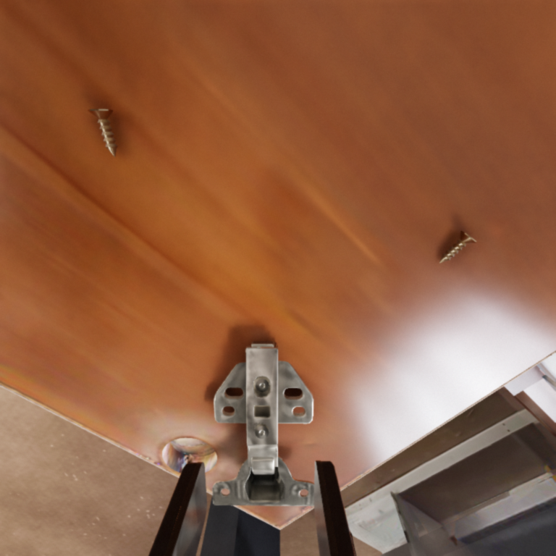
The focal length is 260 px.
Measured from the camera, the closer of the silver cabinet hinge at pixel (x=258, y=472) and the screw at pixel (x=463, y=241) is the screw.
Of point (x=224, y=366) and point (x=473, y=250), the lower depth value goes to point (x=473, y=250).
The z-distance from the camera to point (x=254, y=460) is 5.4 inches.
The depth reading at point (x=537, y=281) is 4.9 inches.
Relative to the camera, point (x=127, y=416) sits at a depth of 6.1 inches.
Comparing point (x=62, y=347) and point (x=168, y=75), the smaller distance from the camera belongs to point (x=168, y=75).
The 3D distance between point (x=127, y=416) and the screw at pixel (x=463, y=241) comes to 8.0 inches.
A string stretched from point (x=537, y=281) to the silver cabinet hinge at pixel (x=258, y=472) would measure 6.8 inches.
